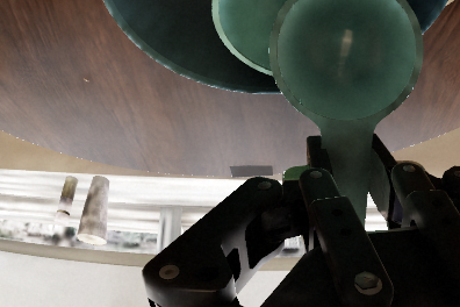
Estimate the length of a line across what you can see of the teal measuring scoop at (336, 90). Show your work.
Physical size ≈ 5.3 cm
Edges: (270, 66), (393, 111)
Size in the image = √((393 - 270)² + (111 - 66)²) = 131 px
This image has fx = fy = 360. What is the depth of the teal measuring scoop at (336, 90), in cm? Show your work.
Distance from the camera = focal length × physical size / size in the image = 360 × 5.3 / 131 = 14.6 cm
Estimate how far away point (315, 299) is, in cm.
7.6
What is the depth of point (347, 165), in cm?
15.5
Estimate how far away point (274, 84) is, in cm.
21.5
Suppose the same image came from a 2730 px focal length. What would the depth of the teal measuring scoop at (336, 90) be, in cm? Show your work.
Distance from the camera = focal length × physical size / size in the image = 2730 × 5.3 / 131 = 110.5 cm
